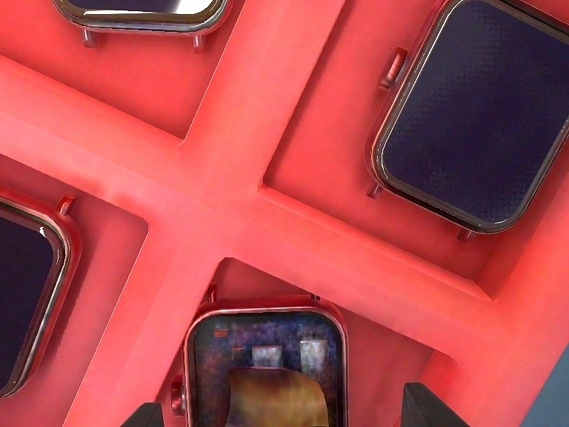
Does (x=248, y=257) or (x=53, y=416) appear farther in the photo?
(x=53, y=416)

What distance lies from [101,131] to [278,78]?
0.117ft

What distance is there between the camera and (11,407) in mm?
150

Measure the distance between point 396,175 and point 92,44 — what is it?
6.6cm

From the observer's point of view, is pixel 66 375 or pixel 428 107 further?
pixel 66 375

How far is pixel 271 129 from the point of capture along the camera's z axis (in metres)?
0.124

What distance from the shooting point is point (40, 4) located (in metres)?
0.134

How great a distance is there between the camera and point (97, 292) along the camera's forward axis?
145 millimetres

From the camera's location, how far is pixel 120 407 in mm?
135

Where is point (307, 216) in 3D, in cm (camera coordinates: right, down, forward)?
(0.5, 0.1, 12.9)

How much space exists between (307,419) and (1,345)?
0.065 m

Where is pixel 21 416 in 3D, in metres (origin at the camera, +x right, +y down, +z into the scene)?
(-0.062, 0.048, 0.151)

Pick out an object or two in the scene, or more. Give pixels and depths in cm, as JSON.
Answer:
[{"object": "smartwatch", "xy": [456, 85], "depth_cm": 12.4}]

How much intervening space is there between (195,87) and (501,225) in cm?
7.0

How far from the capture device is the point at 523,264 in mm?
129

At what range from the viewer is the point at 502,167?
0.127 metres

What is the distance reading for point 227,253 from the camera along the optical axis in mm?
129
